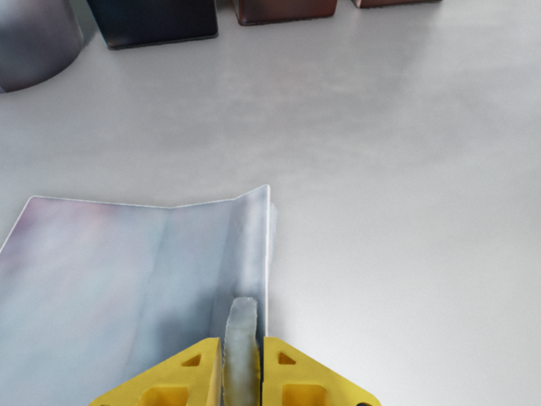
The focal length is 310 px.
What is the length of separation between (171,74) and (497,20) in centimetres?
28.8

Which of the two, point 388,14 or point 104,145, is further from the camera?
point 388,14

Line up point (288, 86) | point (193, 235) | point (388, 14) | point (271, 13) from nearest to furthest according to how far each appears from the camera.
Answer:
1. point (193, 235)
2. point (288, 86)
3. point (271, 13)
4. point (388, 14)

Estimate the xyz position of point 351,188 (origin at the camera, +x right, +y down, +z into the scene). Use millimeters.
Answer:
(47, -9, 184)

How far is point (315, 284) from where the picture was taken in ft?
0.51

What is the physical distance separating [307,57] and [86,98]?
0.551 ft

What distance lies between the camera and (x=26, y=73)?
0.21 meters

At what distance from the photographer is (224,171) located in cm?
18.7

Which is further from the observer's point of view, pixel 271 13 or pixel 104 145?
pixel 271 13

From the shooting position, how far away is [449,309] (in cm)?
15.0

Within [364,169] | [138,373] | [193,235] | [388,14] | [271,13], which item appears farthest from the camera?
[388,14]

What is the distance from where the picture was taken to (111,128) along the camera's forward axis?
0.20 m

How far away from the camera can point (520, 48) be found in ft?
0.86

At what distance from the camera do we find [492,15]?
0.29 m

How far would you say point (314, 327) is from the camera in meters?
0.14

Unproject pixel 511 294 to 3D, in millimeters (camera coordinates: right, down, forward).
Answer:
(115, 44, 155)

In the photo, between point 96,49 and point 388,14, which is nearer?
point 96,49

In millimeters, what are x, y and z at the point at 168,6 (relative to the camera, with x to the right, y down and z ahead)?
(-77, -145, 227)

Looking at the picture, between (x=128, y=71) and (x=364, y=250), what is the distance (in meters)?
0.21

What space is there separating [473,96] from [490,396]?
0.19m

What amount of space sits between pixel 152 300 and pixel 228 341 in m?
0.07

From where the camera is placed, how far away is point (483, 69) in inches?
9.71

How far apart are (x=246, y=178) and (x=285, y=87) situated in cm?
8.6
